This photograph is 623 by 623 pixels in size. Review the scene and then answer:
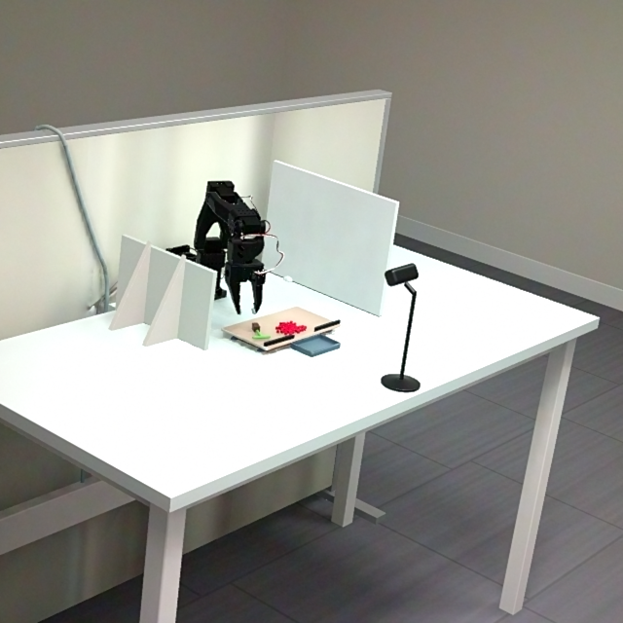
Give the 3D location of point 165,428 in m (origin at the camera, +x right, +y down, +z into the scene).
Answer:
(-0.229, 0.184, 2.116)

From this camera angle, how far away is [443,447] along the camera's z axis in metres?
3.877

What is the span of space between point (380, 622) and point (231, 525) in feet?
1.441

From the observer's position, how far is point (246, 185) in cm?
284.6

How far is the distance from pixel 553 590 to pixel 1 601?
4.306 feet

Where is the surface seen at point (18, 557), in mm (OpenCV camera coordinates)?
(-580, 486, 2663)

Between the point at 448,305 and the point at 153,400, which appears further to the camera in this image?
the point at 448,305

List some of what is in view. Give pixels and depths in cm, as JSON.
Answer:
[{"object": "long thin tube", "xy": [93, 237], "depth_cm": 253.3}, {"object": "beige board", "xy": [316, 327], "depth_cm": 253.9}, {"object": "grey tray", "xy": [310, 345], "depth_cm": 251.5}]

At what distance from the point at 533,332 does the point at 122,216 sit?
85.8 centimetres

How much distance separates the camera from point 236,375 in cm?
234.6

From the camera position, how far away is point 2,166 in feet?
7.627

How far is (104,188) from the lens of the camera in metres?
2.529

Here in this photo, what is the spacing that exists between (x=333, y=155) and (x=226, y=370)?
2.786ft

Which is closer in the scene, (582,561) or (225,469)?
(225,469)

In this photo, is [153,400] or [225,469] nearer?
[225,469]

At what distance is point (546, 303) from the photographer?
291.3 centimetres

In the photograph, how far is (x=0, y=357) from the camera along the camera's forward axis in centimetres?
229.5

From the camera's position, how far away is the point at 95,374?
2.278 m
